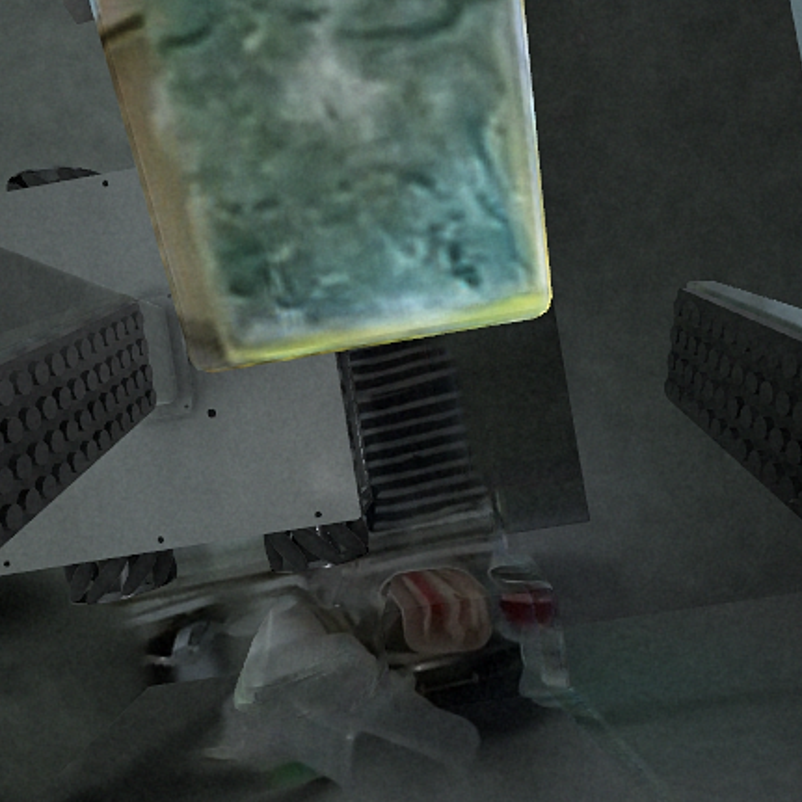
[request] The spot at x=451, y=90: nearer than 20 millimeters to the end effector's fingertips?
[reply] No.
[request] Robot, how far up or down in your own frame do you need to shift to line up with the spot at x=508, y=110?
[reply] I'd say 42 millimeters up.
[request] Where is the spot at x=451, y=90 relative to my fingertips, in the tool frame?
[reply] In the end effector's own frame, reaching the spot at x=451, y=90 takes a move of 8 millimeters to the right, 46 millimeters up and 15 millimeters forward.
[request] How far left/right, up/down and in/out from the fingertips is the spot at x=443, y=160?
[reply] 7 millimeters to the right, 32 millimeters up and 14 millimeters forward, relative to the hand.
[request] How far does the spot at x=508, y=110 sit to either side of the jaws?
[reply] Probably 20 millimeters to the right.
